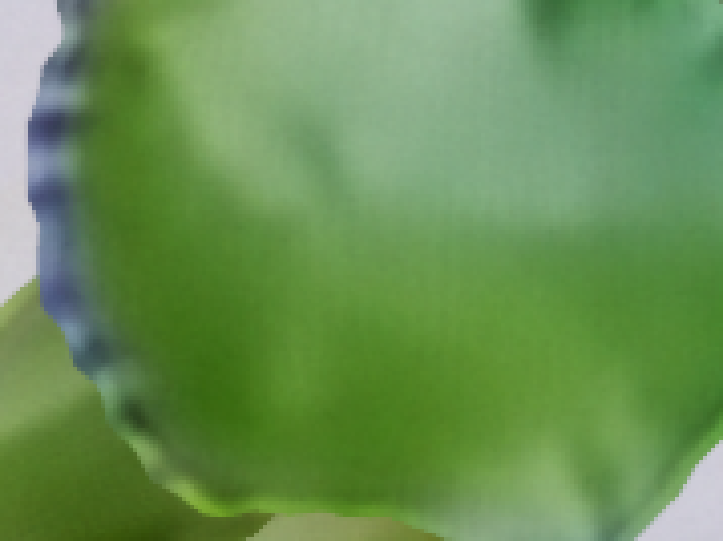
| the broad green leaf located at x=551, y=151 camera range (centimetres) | 15.5 |
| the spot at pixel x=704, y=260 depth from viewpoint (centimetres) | 15.7 |
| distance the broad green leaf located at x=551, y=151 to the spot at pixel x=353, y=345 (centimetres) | 2.2 |
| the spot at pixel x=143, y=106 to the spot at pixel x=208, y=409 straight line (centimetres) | 2.4 |
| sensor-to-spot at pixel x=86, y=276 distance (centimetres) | 14.8 |
